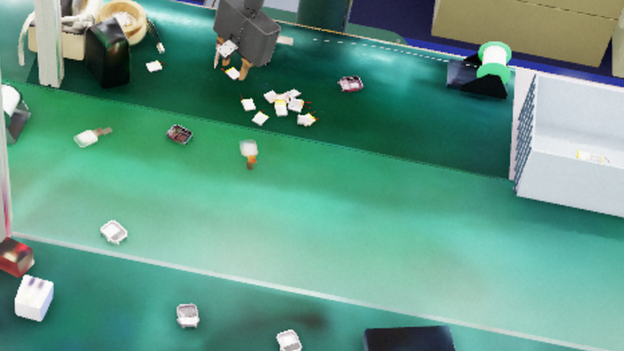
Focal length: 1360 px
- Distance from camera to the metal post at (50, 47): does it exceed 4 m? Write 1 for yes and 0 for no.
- 0
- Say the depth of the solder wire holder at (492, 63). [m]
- Depth: 2.85 m.
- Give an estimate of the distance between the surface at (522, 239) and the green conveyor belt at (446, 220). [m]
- I'd say 0.15 m.
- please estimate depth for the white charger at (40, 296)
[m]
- Somewhere near 2.40 m.
